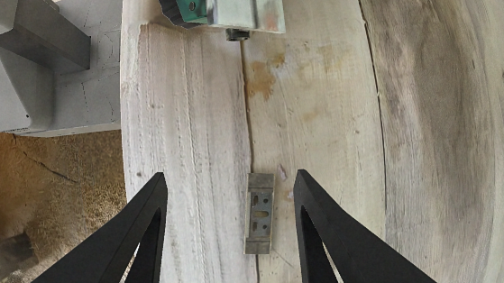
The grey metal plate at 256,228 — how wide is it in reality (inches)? 1 in
